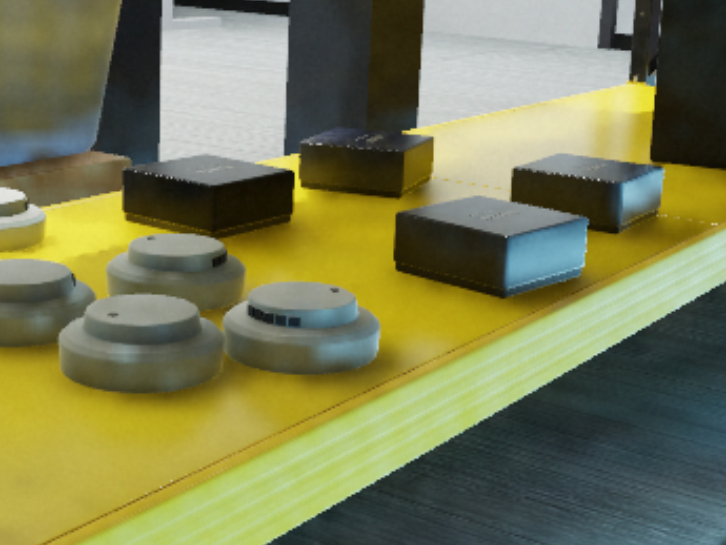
Input: The spot at (x=97, y=503): more than 1 foot from the lens or not?
Output: Yep.
Input: The small black box at (x=470, y=232): more than 1.7 feet from the lens or not?
Output: Yep.
Input: The spot at (x=714, y=118): more than 9 feet from the lens or not?
Output: Nope.
Input: The spot at (x=245, y=129): more than 5 feet from the lens or not?
Output: Yep.
Input: The spot at (x=661, y=114): more than 7 feet from the lens or not?
Output: Nope.
Input: The spot at (x=706, y=150): more than 3 feet from the lens or not?
Output: Yep.
Input: What's the distance to the spot at (x=577, y=447) from the camera position? (in feet) Leave out the unit.
Output: 4.5
